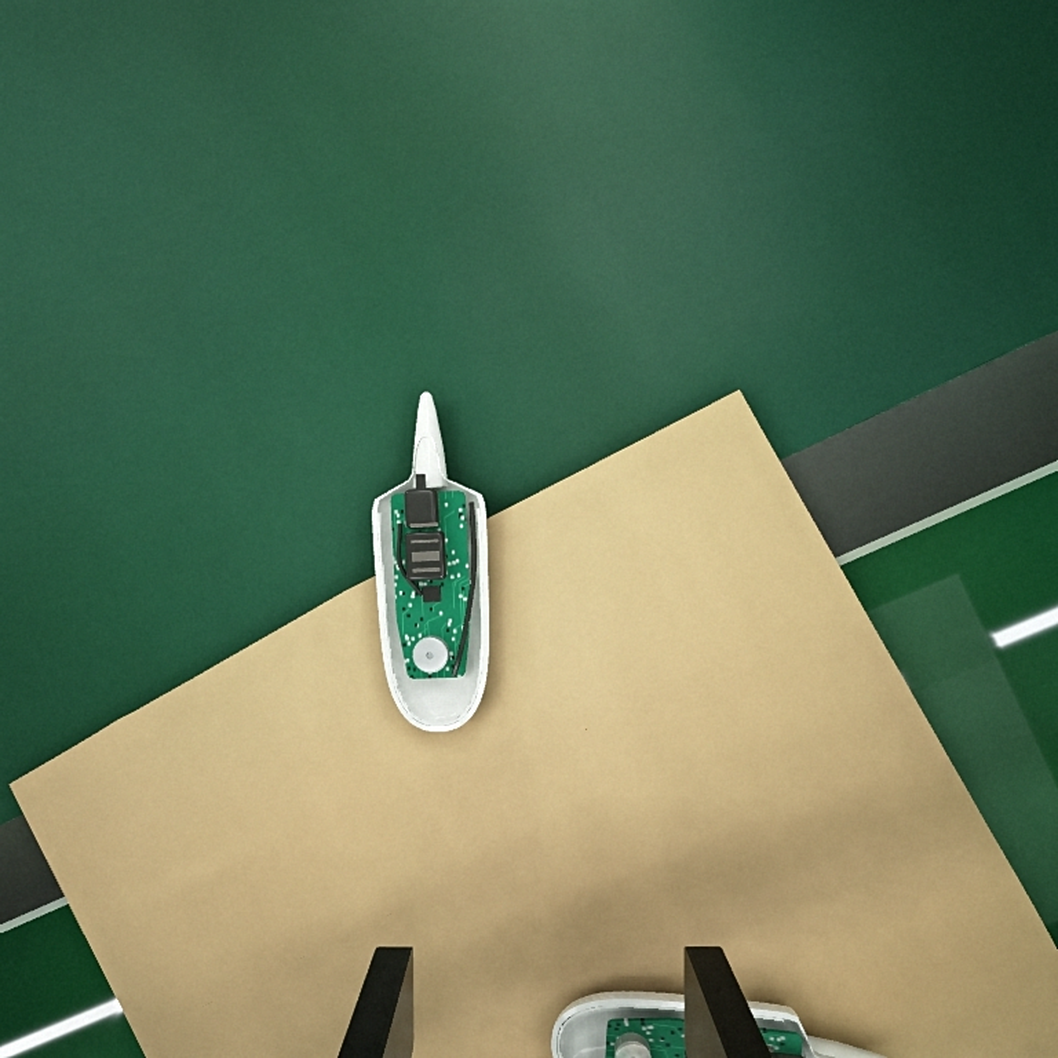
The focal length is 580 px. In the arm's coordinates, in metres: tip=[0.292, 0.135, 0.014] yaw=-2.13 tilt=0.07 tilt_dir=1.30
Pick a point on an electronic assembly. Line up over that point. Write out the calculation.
Electronic assembly: pixel (442, 613)
Where the gripper would land: (556, 814)
Offset right in the picture: about -0.037 m
Offset up in the picture: about 0.072 m
Picture right, in the arm's axes = (cos(yaw), sin(yaw)) = (cos(-2.13), sin(-2.13)) = (-0.531, -0.848)
Picture up, in the arm's axes = (-sin(yaw), cos(yaw)) = (0.848, -0.531)
Move = offset right * picture right + offset up * picture up = -0.037 * (-0.531, -0.848) + 0.072 * (0.848, -0.531) = (0.081, -0.007) m
Target = tip + move = (0.292, 0.135) + (0.081, -0.007) = (0.373, 0.128) m
Length of the move = sqrt(0.081^2 + (-0.007)^2) = 0.081 m
Lined up before moving (within 0.02 m)? 0.081 >= 0.02, so no
